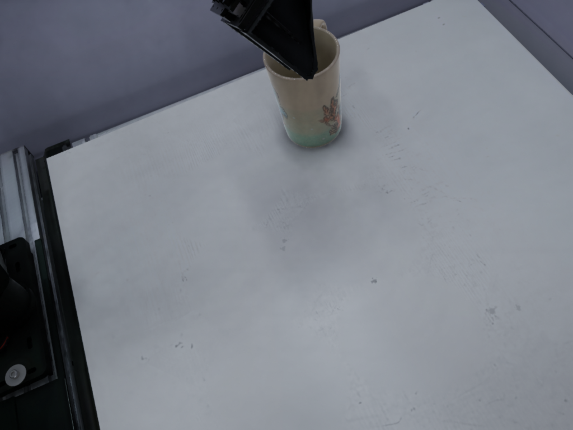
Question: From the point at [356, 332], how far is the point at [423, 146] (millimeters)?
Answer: 273

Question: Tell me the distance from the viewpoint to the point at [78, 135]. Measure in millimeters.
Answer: 888

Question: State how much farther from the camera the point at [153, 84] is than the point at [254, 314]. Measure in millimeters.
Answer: 205

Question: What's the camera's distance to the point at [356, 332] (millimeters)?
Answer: 625

